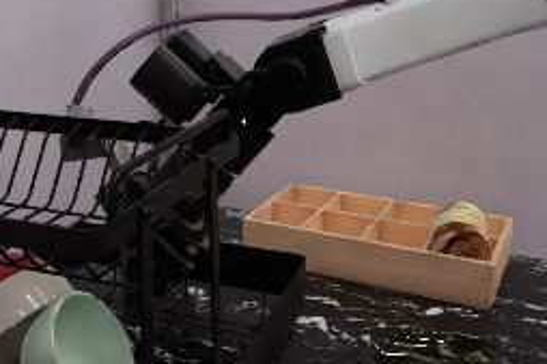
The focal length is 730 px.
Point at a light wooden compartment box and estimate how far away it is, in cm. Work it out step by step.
Location: (401, 250)
Edge pixels: (243, 221), (505, 265)
Size in the image = √((505 − 243)² + (265 − 221)²) = 266 px
True size ≈ 31.5 cm
Distance from the camera = focal length × true size ÷ size in the image = 730 × 31.5 ÷ 266 = 86.4 cm
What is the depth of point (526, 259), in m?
0.94
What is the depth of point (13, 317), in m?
0.58
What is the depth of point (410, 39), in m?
0.56
